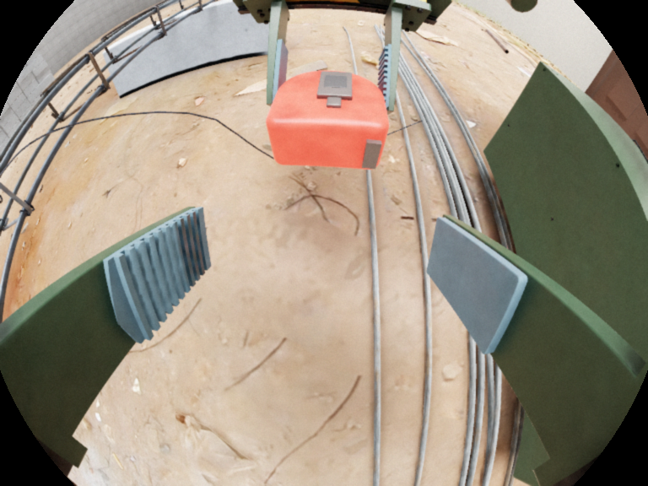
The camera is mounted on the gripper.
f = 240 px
Is the red tape measure at x=308, y=125 or the grey rebar cage at x=163, y=33 the nearer one? The red tape measure.
Is the spot at pixel x=132, y=74 or the loose rebar bar at x=378, y=383 the nearer one? The loose rebar bar at x=378, y=383.
Is the plastic bag scrap at x=201, y=459 or the spot at pixel x=341, y=161 the nearer one? The spot at pixel x=341, y=161.
Is the spot at pixel x=580, y=173 or the spot at pixel x=397, y=320 the nearer one? The spot at pixel x=580, y=173.
depth from camera for the spot at pixel x=544, y=197 19.6 cm.
